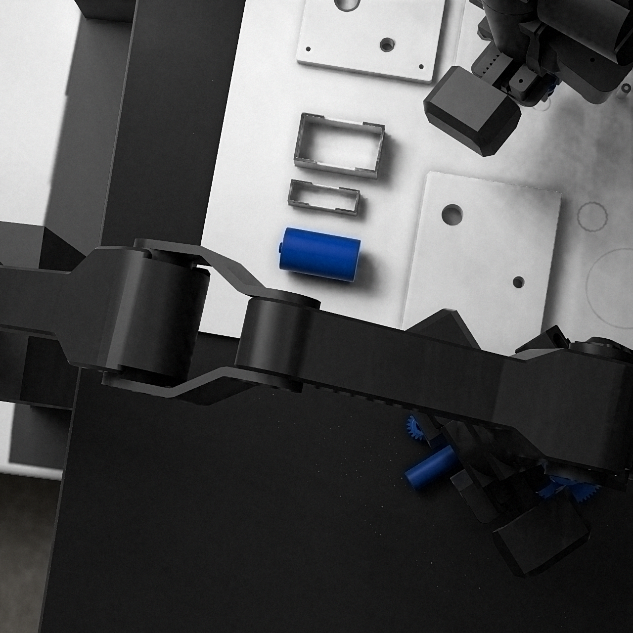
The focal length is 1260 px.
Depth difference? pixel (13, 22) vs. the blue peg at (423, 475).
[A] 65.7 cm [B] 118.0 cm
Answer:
[A] 65.7 cm
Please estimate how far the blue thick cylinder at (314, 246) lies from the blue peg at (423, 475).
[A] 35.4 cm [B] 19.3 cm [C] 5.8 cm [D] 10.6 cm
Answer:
[B] 19.3 cm
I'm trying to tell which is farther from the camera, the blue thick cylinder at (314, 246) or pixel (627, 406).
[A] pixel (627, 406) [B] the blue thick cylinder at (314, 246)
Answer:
[B] the blue thick cylinder at (314, 246)
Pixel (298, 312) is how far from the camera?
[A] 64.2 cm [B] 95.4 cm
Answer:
[A] 64.2 cm
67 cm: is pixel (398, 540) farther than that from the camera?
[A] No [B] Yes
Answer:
[B] Yes
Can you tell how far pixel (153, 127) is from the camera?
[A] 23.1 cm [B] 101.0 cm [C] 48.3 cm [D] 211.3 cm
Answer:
[B] 101.0 cm
